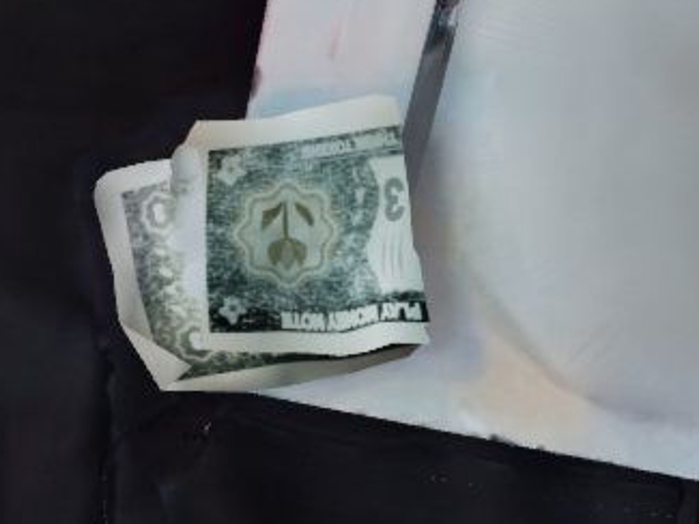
In this picture, how far from the camera is the dollar bill at (278, 271)?
51.7 cm

Could you estimate how far pixel (207, 205) is from the camera?
52.6 cm

Find the distance between pixel (65, 484) and the camera.
52.5 cm

How much distance lies between pixel (65, 484) and the dollar bill at (278, 271), point to point?
8.4 cm

